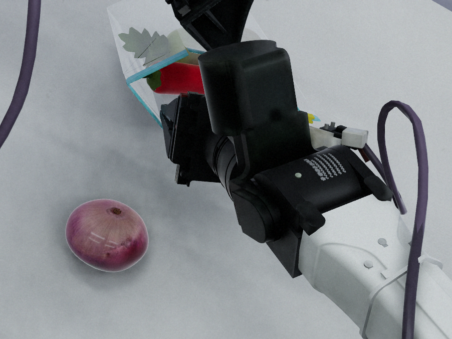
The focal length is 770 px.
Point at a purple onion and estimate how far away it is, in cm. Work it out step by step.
Position in the image: (106, 242)
Edges: (69, 216), (144, 253)
Apparent size = sqrt((144 - 69)^2 + (253 - 216)^2) = 84 px
Real size: about 8.2 cm
Depth = focal length * real size / apparent size = 770 * 8.2 / 84 = 75.2 cm
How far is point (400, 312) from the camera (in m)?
0.428
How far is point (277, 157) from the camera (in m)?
0.540
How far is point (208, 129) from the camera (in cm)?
64.4
